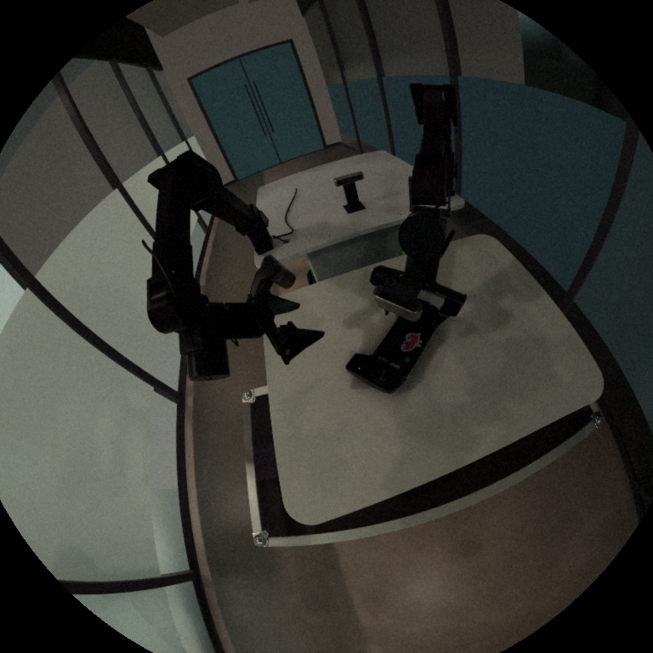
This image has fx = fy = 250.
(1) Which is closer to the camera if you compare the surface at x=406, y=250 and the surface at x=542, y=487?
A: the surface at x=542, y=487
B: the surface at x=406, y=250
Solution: B
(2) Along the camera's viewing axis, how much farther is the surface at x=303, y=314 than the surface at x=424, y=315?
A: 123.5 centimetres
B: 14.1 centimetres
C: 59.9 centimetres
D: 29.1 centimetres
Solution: B
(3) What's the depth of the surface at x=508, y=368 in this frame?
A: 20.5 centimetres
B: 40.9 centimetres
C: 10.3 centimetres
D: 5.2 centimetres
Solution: B
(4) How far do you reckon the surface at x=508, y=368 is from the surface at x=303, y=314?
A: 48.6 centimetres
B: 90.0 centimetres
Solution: A
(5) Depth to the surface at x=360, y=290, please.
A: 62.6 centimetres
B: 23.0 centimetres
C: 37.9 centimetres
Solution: A
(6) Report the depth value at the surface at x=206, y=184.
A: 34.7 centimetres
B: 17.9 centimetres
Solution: A
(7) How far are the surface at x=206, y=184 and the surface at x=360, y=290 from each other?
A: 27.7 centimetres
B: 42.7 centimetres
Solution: B
